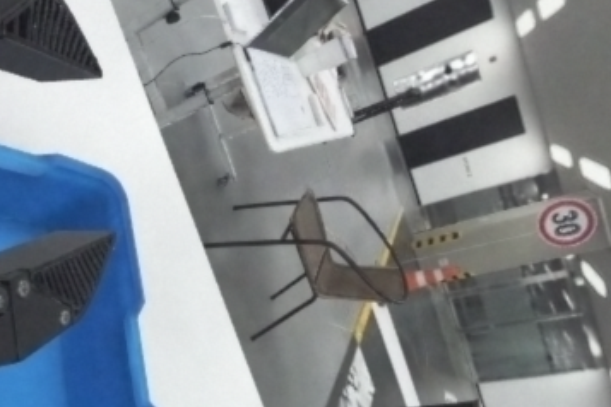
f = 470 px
How far the fingers are from point [139, 100]? Measure in cm. Digits only. 43.9
